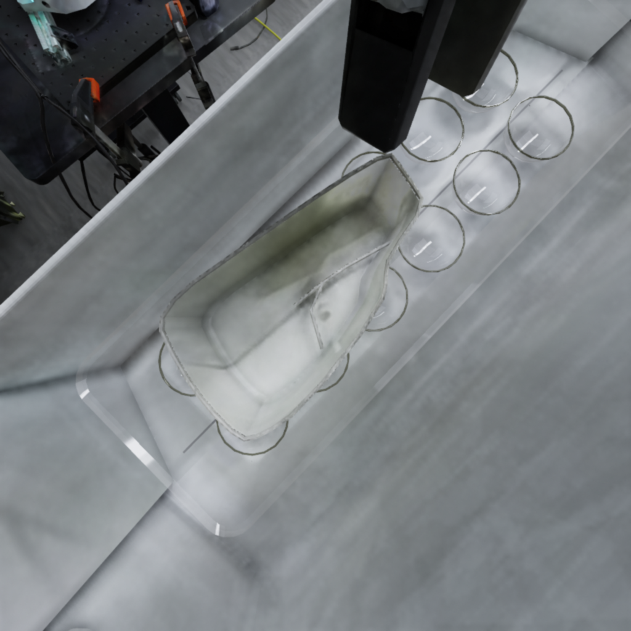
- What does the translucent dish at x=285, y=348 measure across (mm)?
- Looks like 74 mm.
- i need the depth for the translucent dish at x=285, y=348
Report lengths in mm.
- 134 mm or so.
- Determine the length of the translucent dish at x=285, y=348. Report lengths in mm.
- Approximately 132 mm.
